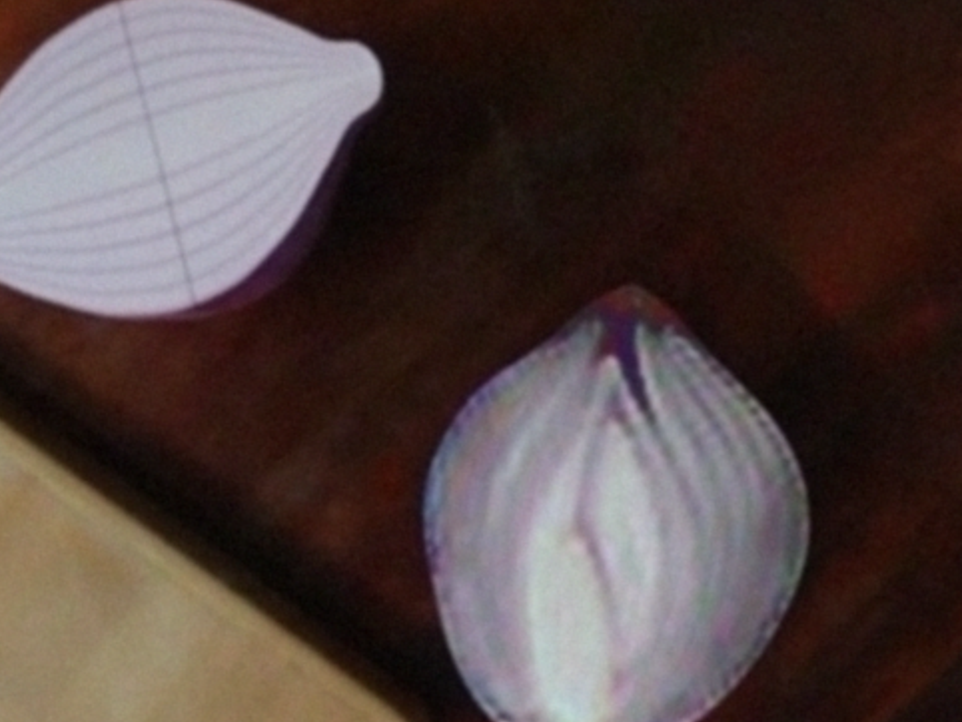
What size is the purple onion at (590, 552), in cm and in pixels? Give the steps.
Actual size ≈ 8.4 cm
Opposite edges: (459, 670), (758, 404)
Size in pixels = √((758 - 459)² + (670 - 404)²) = 400 px
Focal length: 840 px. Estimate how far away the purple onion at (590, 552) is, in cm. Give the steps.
Depth = focal length × actual size / size in pixels = 840 × 8.4 / 400 = 17.6 cm
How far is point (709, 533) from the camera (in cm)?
17.7
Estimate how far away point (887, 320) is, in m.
0.218
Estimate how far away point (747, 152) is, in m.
0.222
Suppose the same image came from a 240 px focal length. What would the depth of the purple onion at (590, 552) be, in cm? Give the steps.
Depth = focal length × actual size / size in pixels = 240 × 8.4 / 400 = 5.0 cm
